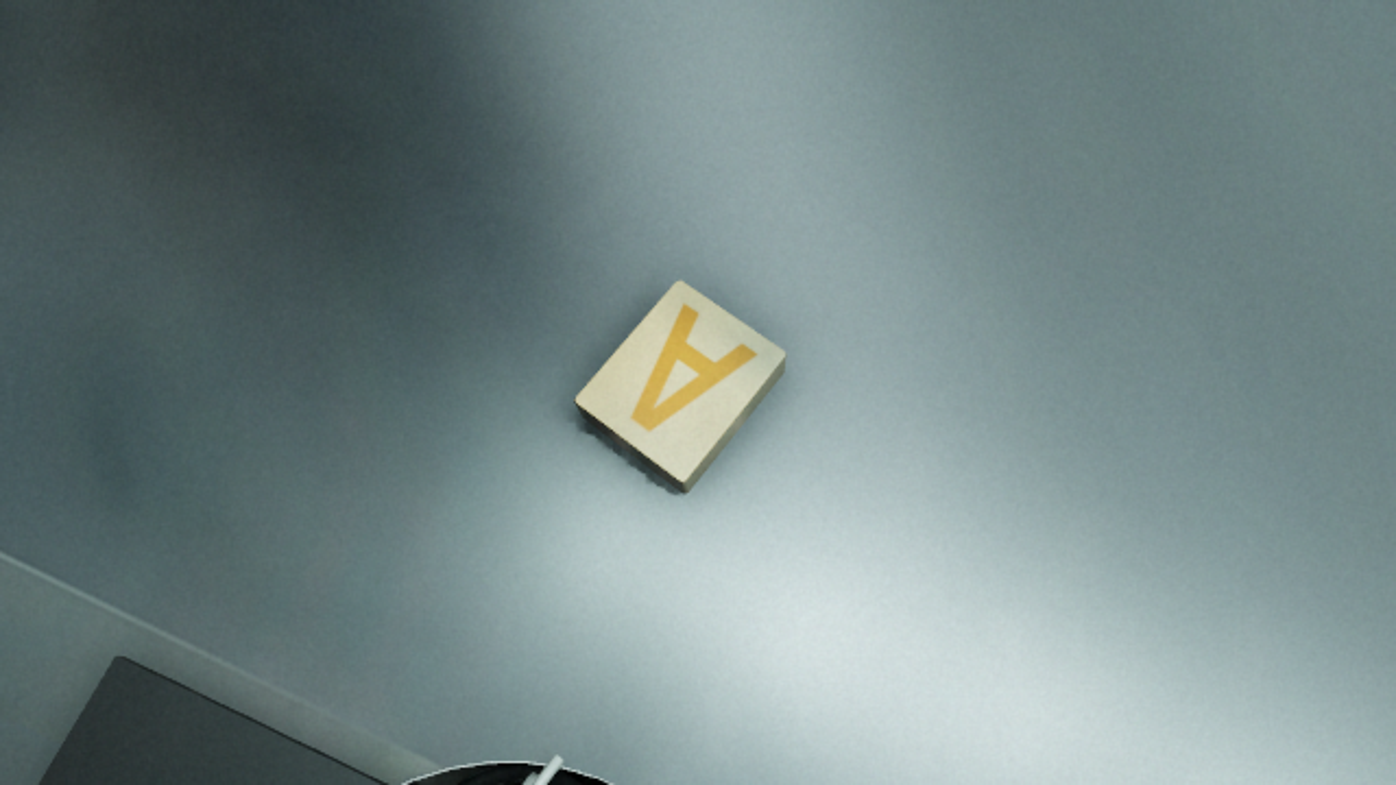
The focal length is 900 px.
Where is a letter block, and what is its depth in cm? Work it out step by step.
Position in the image: (714, 367)
Endpoints: (627, 451), (734, 317)
Size in pixels = √((734 − 627)² + (451 − 317)²) = 171 px
True size ≈ 3.5 cm
Depth = focal length × true size ÷ size in pixels = 900 × 3.5 ÷ 171 = 18.4 cm
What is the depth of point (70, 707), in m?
0.174
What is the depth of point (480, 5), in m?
0.230
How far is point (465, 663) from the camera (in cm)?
17.4
